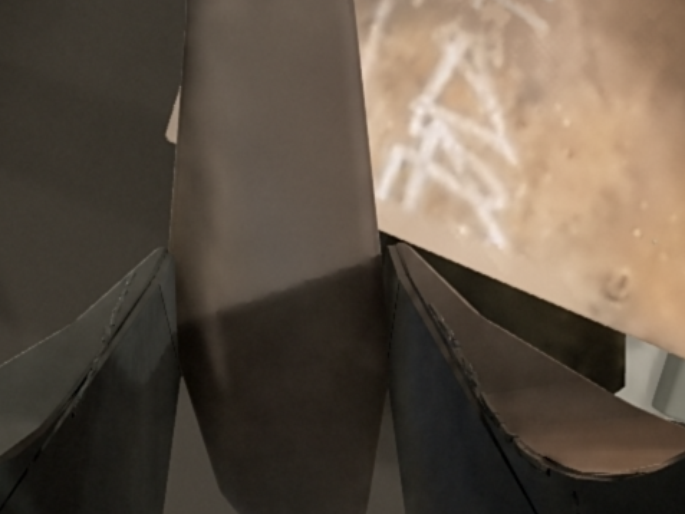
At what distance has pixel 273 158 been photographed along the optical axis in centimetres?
14.0

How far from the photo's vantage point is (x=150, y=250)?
72.8 cm

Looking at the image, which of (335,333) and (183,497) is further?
(183,497)

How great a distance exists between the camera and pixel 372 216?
14.1cm

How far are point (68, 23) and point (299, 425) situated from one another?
62.1 cm

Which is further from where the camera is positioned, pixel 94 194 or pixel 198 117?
pixel 94 194

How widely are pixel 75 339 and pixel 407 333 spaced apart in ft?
0.134

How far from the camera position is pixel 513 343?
0.101 metres

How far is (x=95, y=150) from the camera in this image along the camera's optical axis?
71.5 cm

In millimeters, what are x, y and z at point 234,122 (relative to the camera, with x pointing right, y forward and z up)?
(-15, 139, 19)

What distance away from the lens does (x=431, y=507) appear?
112 mm

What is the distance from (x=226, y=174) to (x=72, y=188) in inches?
23.83

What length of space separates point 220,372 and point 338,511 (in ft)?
0.084

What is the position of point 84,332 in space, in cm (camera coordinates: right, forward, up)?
(-2.7, 10.5, -0.8)

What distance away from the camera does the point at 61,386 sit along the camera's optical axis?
0.090 metres

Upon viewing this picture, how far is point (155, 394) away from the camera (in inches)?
4.97
